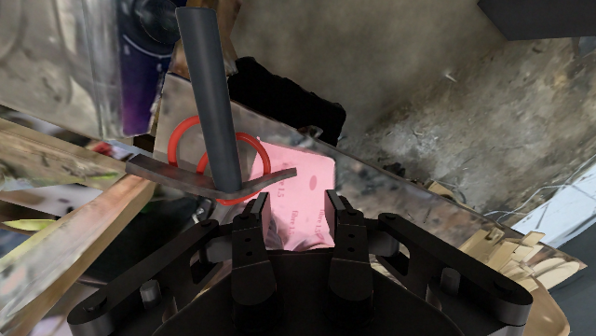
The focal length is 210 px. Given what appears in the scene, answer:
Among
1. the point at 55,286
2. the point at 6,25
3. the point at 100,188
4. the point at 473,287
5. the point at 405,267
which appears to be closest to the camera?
the point at 473,287

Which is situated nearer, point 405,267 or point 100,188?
point 405,267

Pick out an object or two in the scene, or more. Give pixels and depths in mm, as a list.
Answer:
- tan strip [507,247]: 274 mm
- red handled scissors [188,123]: 214 mm
- dark handled hammer [198,21]: 152 mm

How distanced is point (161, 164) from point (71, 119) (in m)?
0.098

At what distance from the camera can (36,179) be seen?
0.251 m

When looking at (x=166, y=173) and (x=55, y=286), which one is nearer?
(x=55, y=286)

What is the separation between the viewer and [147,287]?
0.068m

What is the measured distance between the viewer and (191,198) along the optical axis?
254mm

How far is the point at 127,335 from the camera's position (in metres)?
0.060

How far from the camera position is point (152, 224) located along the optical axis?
26.2 cm

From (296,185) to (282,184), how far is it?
1.7 centimetres

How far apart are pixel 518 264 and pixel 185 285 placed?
1.401ft

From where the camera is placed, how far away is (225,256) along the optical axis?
107mm

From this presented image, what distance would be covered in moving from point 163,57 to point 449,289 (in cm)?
28.7

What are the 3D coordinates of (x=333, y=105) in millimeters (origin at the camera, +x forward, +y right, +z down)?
(568, 97, -168)

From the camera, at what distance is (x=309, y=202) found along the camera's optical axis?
0.274 meters

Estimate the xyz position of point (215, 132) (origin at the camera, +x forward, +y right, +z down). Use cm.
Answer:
(19.0, -7.5, -3.3)

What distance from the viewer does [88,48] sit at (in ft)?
0.580
